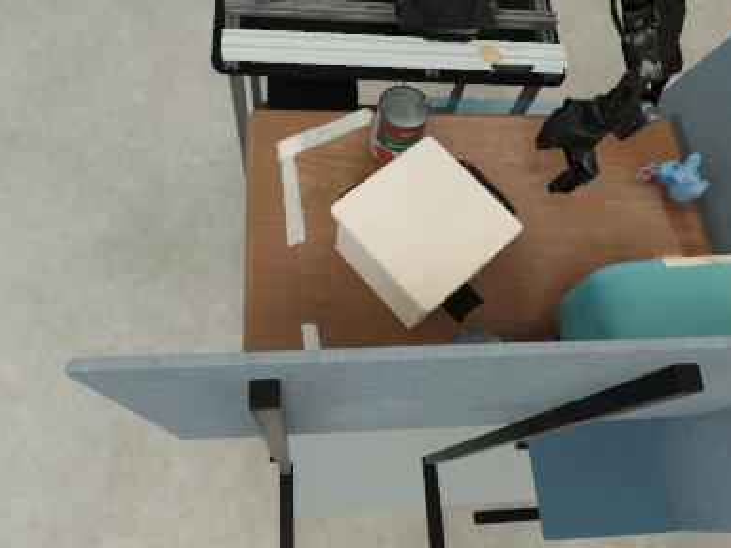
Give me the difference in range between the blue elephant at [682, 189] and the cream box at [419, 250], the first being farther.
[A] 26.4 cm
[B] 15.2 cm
B
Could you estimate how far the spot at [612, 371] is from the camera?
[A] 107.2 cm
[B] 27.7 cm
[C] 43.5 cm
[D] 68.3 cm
C
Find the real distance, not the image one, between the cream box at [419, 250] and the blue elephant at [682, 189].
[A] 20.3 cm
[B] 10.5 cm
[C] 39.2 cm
C
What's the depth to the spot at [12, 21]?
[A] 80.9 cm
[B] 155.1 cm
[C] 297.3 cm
B
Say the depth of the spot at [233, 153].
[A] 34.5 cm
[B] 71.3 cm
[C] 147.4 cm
C
